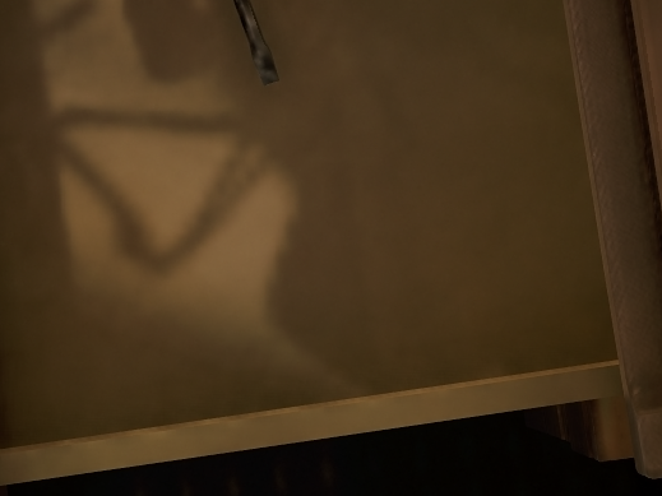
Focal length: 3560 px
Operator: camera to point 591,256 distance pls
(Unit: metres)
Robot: around 1.38 metres
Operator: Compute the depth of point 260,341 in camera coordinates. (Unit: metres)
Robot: around 1.37 metres
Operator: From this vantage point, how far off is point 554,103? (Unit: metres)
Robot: around 1.38 metres
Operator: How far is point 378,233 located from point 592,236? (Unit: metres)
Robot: around 0.08 metres
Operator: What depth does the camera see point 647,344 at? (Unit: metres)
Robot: around 1.22 metres
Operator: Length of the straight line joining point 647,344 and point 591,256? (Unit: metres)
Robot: around 0.15 metres
